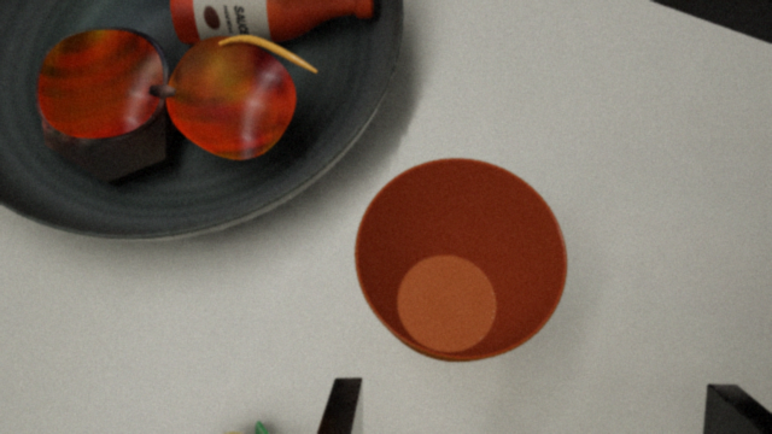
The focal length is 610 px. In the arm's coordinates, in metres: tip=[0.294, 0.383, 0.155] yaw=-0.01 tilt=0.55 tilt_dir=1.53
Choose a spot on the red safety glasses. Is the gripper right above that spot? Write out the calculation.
Red safety glasses: pixel (232, 84)
Where the gripper would land: (474, 419)
Offset right in the image ≈ -0.119 m
Offset up in the image ≈ 0.153 m
Image right, in the arm's axes = (cos(yaw), sin(yaw)) = (cos(-0.01), sin(-0.01)) = (1.000, -0.010)
Image up, in the arm's axes = (-sin(yaw), cos(yaw)) = (0.010, 1.000)
Move = offset right × image right + offset up × image up = -0.119 × (1.000, -0.010) + 0.153 × (0.010, 1.000) = (-0.117, 0.154) m
Target = tip + move = (0.294, 0.383) + (-0.117, 0.154) = (0.177, 0.537) m
Length of the move = √((-0.117)² + 0.154²) = 0.193 m
Lined up (within 0.02 m)? 0.193 ≥ 0.02, so no
